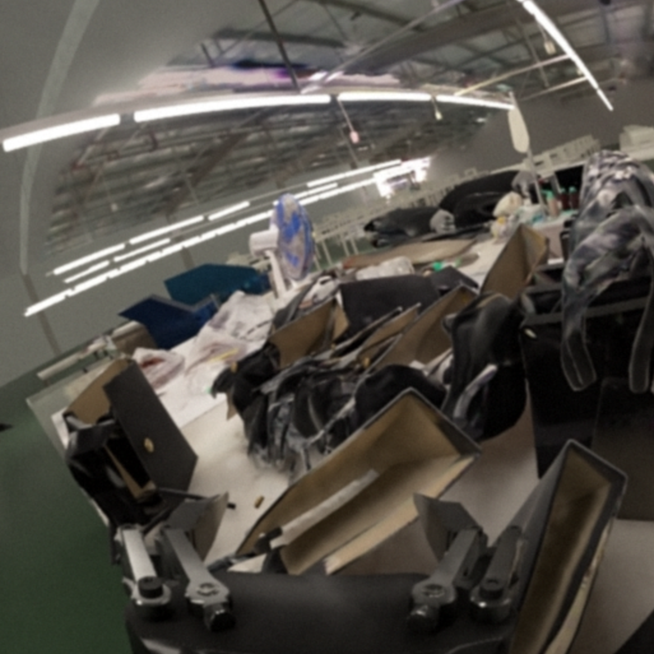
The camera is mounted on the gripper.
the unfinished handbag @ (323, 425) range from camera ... 20.8 inches
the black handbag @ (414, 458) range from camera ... 15.0 inches
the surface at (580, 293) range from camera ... 10.4 inches
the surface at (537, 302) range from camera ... 15.5 inches
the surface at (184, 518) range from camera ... 5.3 inches
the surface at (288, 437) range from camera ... 24.7 inches
